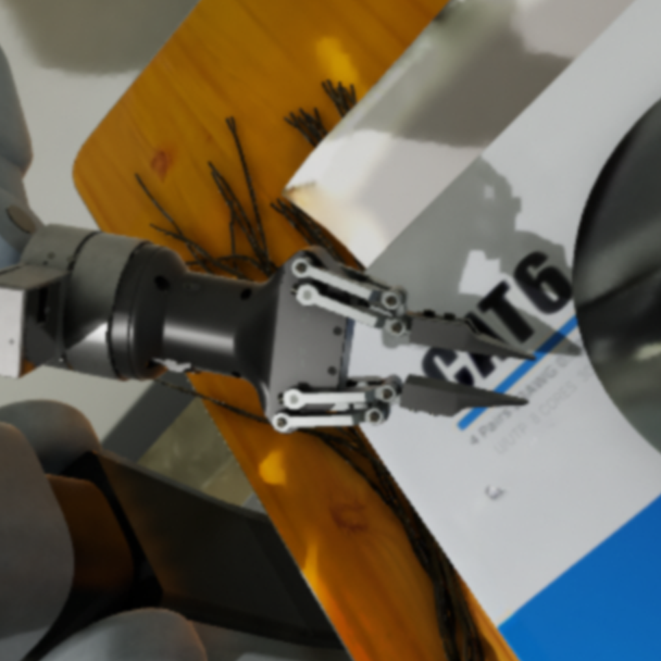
> distance from camera to pixel 560,204 (mm)? Just the number.
554
> Report the depth value at pixel 62,656. Use mm. Just the number.
720
> So how far away from us is pixel 60,354 in this picture (mm)? Just the number.
509
> distance from camera to pixel 530,119 (mm)? Just the number.
576
> Is pixel 558,165 at less than 300 mm from the camera?
no
